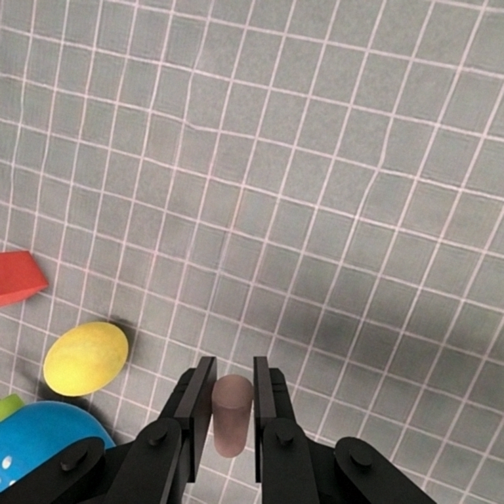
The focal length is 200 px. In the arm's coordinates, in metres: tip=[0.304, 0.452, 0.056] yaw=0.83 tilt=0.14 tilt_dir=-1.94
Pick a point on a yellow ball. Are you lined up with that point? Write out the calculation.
Yellow ball: at (99, 352)
Where the gripper would land: (258, 299)
Gap right in the picture ≈ -0.144 m
Gap up in the picture ≈ -0.041 m
Picture right, in the arm's axes = (cos(yaw), sin(yaw)) = (cos(0.83), sin(0.83)) = (0.675, 0.738)
Picture up, in the arm's axes = (-sin(yaw), cos(yaw)) = (-0.738, 0.675)
Move = gap right × picture right + gap up × picture up = -0.144 × (0.675, 0.738) + (-0.041) × (-0.738, 0.675) = (-0.067, -0.134) m
New position = tip + move = (0.304, 0.452) + (-0.067, -0.134) = (0.237, 0.318) m
Distance to move = √((-0.067)² + (-0.134)²) = 0.150 m
Lined up (within 0.02 m)? 0.150 ≥ 0.02, so no
